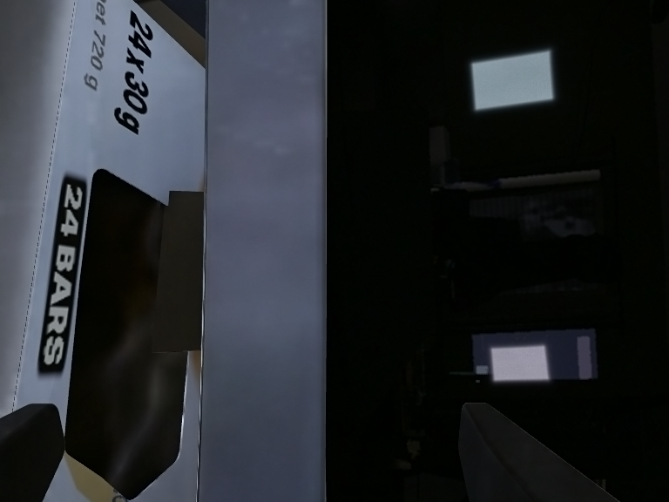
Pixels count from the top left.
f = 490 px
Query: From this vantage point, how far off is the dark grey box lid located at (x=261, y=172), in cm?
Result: 12.4 centimeters
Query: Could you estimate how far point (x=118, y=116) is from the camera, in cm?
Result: 19.4 centimeters
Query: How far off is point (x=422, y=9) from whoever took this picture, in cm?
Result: 38.1 centimeters
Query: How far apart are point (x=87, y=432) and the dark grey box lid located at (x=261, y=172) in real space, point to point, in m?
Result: 0.132 meters
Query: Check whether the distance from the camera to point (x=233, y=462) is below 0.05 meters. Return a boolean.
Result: false
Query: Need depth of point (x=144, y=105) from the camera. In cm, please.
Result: 20.9 centimeters
